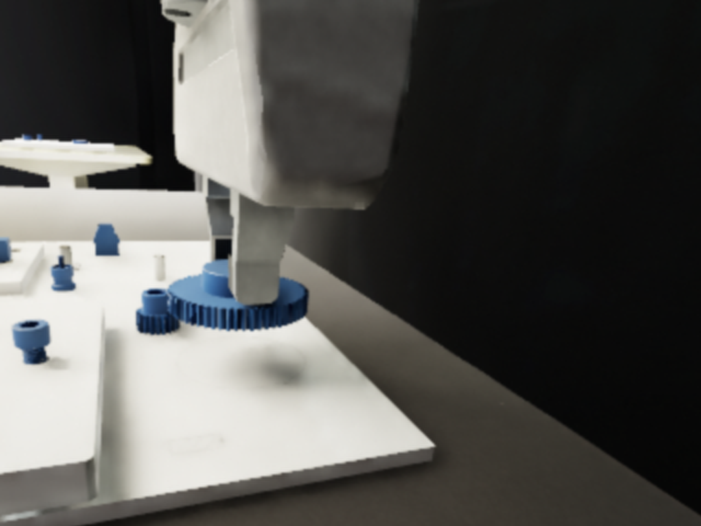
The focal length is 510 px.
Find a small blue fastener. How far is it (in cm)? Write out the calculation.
Location: (24, 339)
Opposite edges: (29, 320), (34, 364)
Apparent span = sqrt((34 - 29)^2 + (364 - 320)^2) = 44 px
Actual span: about 1.7 cm
Distance = focal length * actual span / apparent span = 510 * 1.7 / 44 = 19.7 cm
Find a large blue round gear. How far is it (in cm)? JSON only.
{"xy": [208, 287], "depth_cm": 22.0}
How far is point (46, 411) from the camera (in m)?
0.164
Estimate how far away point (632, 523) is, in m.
0.162
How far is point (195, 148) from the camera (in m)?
0.211
